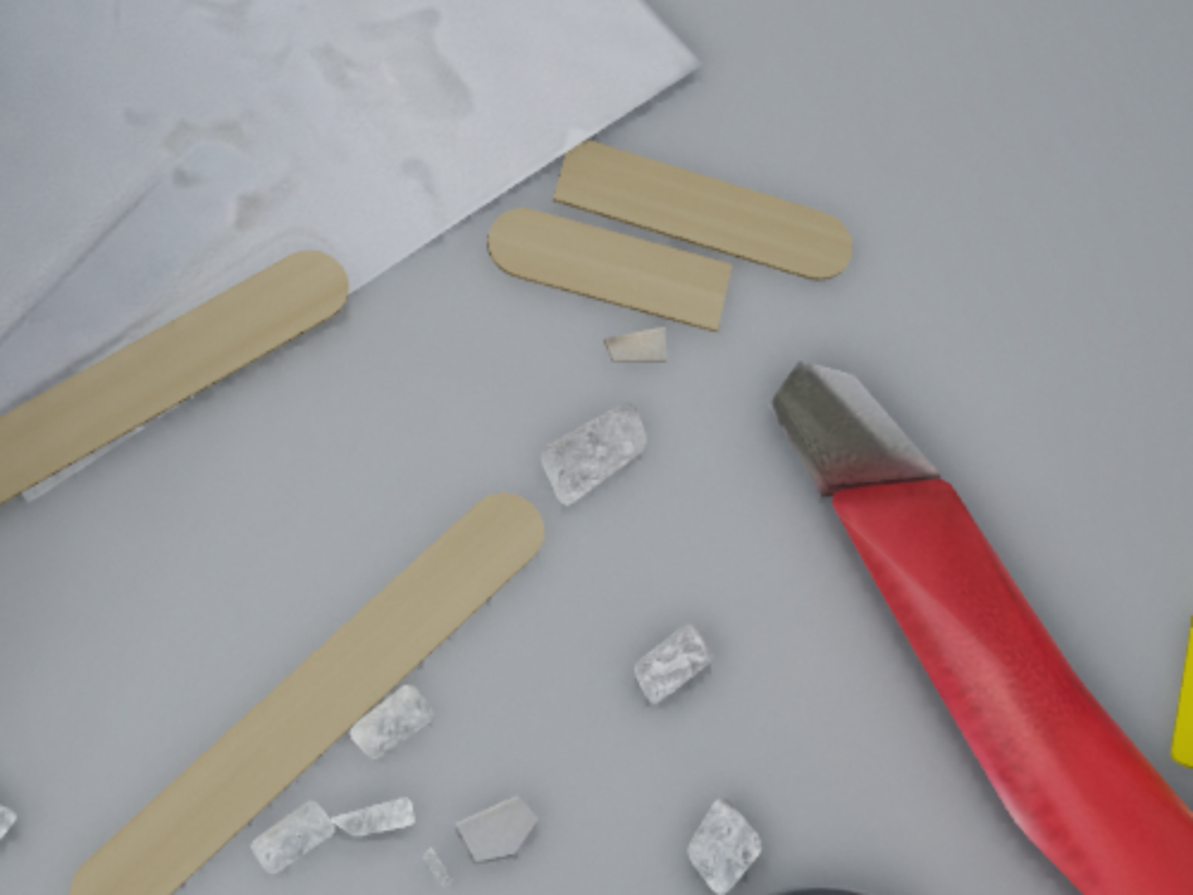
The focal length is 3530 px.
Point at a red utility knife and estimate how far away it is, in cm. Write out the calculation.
Position in the image: (938, 554)
Edge pixels: (942, 699), (1042, 625)
Size in the image = sqrt((1042 - 942)^2 + (699 - 625)^2) = 124 px
Physical size: about 3.1 cm
Distance from the camera = focal length * physical size / size in the image = 3530 * 3.1 / 124 = 88.2 cm
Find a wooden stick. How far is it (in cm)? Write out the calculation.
Position in the image: (177, 838)
Edge pixels: (279, 684), (333, 744)
Size in the image = sqrt((333 - 279)^2 + (744 - 684)^2) = 81 px
Physical size: about 1.9 cm
Distance from the camera = focal length * physical size / size in the image = 3530 * 1.9 / 81 = 82.8 cm
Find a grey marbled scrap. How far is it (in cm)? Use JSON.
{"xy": [564, 464], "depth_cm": 86.5}
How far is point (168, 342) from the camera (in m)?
0.864
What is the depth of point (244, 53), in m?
0.900
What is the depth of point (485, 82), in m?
0.902
